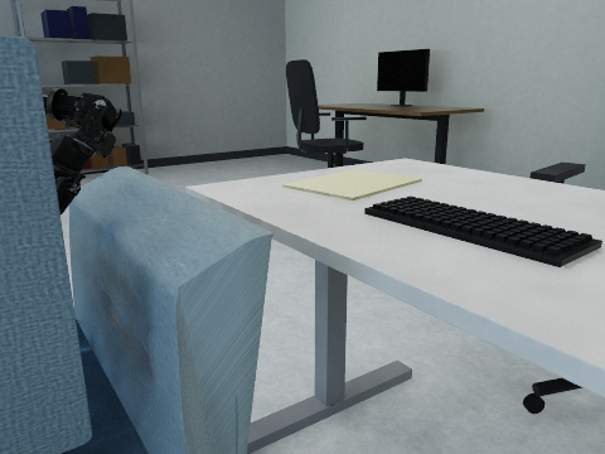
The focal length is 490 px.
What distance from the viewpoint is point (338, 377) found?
1.465m

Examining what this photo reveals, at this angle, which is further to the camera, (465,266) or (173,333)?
(465,266)

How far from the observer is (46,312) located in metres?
0.494

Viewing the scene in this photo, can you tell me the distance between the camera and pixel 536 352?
486 mm

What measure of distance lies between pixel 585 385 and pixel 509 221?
39.9 centimetres

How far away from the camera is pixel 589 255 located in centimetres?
71.2

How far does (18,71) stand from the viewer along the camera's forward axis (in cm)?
43.3

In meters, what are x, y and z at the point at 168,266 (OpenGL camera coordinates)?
(-0.155, -0.046, -0.564)

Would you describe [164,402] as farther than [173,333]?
Yes

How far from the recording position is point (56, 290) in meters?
0.495

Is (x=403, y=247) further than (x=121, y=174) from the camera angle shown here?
No

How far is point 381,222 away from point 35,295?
56.9 cm

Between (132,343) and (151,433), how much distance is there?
0.382 ft

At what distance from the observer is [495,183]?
120.1 centimetres

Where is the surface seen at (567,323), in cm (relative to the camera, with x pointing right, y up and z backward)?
(27.3, -9.9, -51.5)

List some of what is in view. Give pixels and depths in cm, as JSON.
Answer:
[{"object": "keyboard", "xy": [460, 221], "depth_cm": 81.2}]

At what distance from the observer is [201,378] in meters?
0.550

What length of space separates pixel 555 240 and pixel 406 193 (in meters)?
0.417
